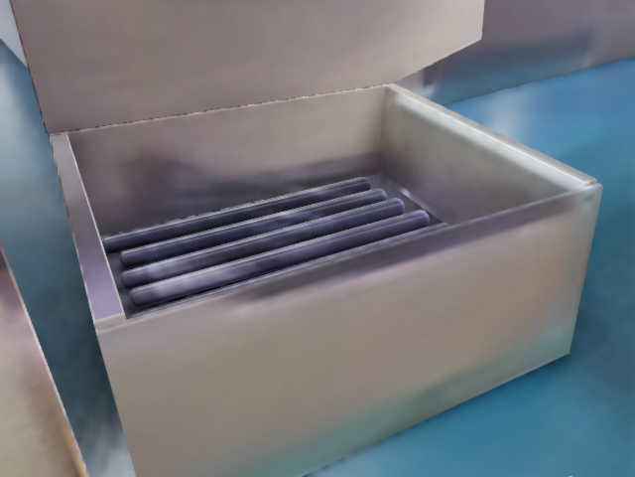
| est. distance the surface at [120, 430] to the dark grey rod at [303, 254] | 8.4 centimetres |
| range to the surface at [198, 413] | 12.4 centimetres |
| extra depth of the dark grey rod at [303, 254] over the surface at [120, 430] | 3.6 centimetres |
| the surface at [633, 162]–the surface at [617, 238] distance | 10.4 centimetres |
| the surface at [617, 238] behind the surface at [183, 165] (depth) | 4.0 centimetres |
| the surface at [312, 58] depth | 22.7 centimetres |
